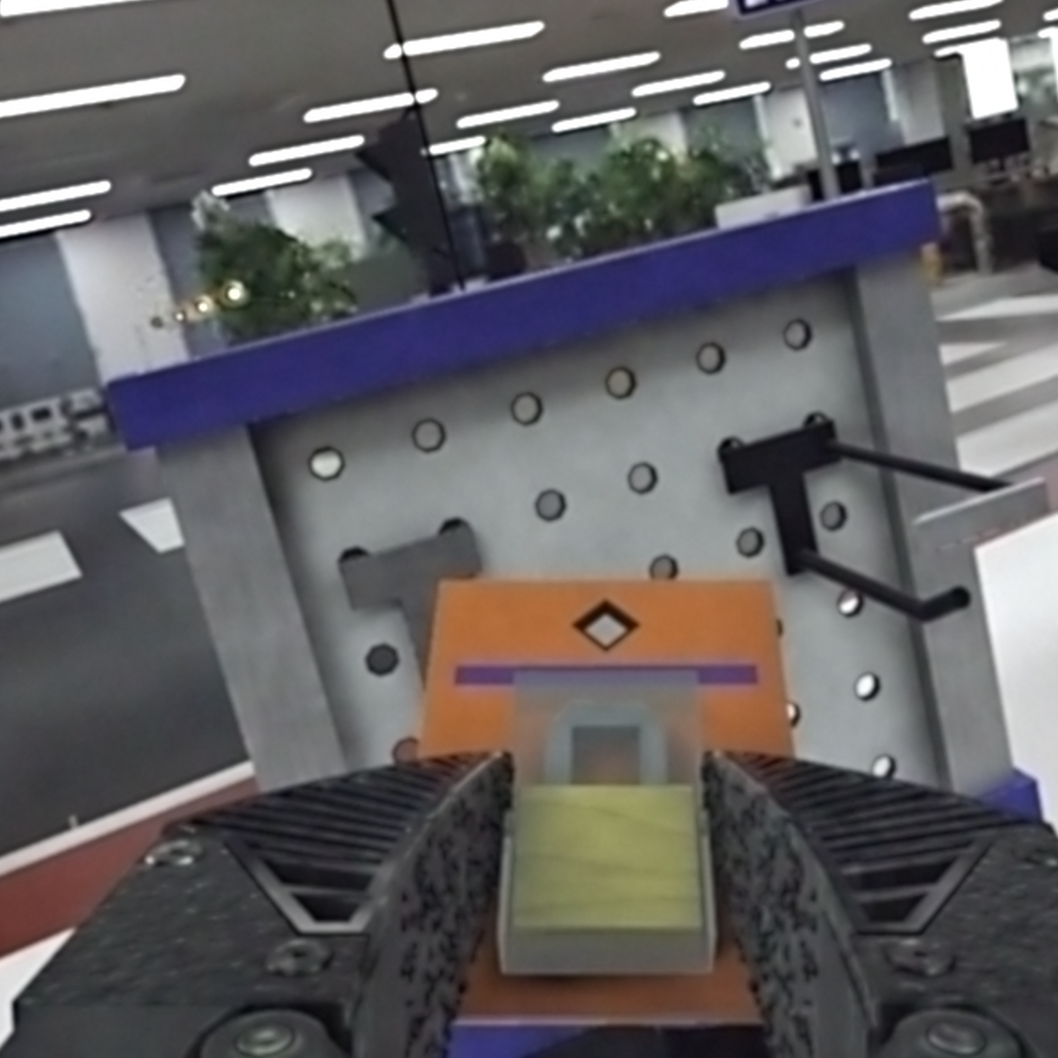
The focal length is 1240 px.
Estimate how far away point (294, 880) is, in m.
0.113
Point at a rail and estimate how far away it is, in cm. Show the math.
Location: (754, 247)
Endpoints: (115, 416), (937, 202)
Size in the image = sqrt((937 - 115)^2 + (416 - 202)^2) = 849 px
Real size ≈ 20.5 cm
Distance = focal length * real size / size in the image = 1240 * 20.5 / 849 = 29.9 cm
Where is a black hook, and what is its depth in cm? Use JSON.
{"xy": [819, 450], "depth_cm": 32.8}
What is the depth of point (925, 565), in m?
0.336
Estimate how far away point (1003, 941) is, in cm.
9.7
